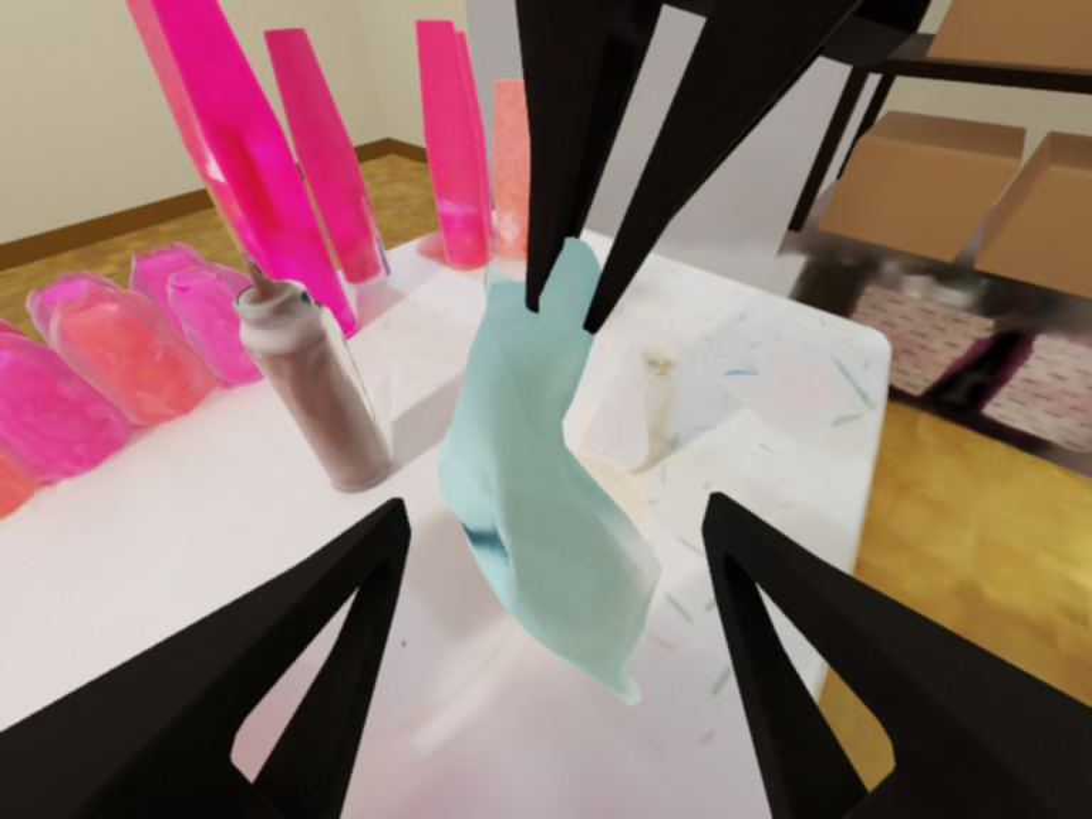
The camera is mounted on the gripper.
The brown squeeze bottle seen at (312, 371) — how wide is it in reality?

Roughly 6.2 cm

What's the distance to the wrapped cup seen at (113, 330) from the camera position?

Roughly 39.9 cm

